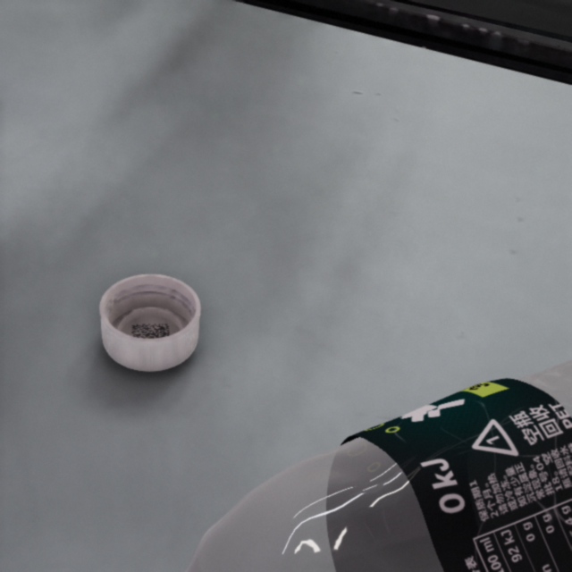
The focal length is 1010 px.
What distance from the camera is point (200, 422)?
11.39 inches

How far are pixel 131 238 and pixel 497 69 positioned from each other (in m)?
0.207

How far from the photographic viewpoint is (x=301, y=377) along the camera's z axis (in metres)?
0.306

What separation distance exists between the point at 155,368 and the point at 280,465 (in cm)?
4.9

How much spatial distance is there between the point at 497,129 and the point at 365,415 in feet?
0.581

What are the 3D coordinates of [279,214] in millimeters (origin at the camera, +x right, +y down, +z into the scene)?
(-2, -26, 366)

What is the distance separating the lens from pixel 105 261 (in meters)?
0.339

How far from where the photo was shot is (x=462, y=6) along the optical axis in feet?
1.666

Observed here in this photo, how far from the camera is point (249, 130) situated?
40.8 centimetres

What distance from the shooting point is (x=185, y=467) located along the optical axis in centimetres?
27.6

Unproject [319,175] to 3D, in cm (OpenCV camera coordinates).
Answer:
(1.3, -4.2, 38.7)

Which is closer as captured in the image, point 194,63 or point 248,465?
point 248,465

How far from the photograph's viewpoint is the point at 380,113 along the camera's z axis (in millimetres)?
426

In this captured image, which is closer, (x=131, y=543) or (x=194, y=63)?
(x=131, y=543)

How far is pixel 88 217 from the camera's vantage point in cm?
35.6

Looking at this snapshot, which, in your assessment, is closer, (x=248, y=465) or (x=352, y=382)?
(x=248, y=465)

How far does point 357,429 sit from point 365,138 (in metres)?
0.156
